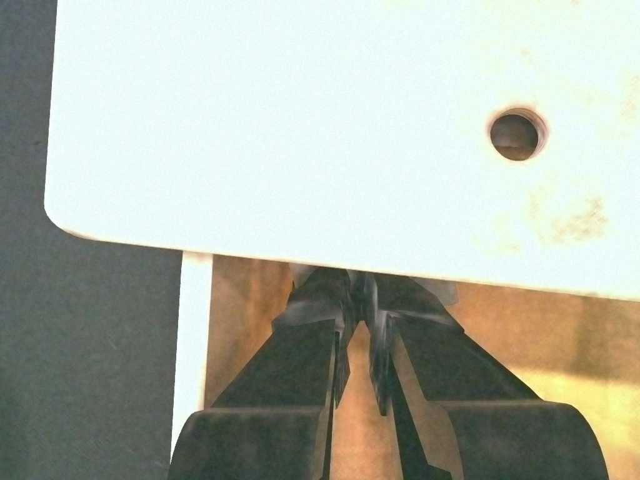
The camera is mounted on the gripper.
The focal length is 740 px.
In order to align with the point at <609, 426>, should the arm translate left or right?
It's right for the point at <609, 426>.
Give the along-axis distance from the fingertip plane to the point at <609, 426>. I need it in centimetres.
0.5 cm or so.
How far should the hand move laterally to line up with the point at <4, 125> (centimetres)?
Probably 11.0 cm left.
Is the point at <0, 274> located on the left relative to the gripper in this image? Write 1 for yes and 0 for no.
1
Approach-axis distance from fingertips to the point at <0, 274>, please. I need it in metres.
It's 0.057 m.
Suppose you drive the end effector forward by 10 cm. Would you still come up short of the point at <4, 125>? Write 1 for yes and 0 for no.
0
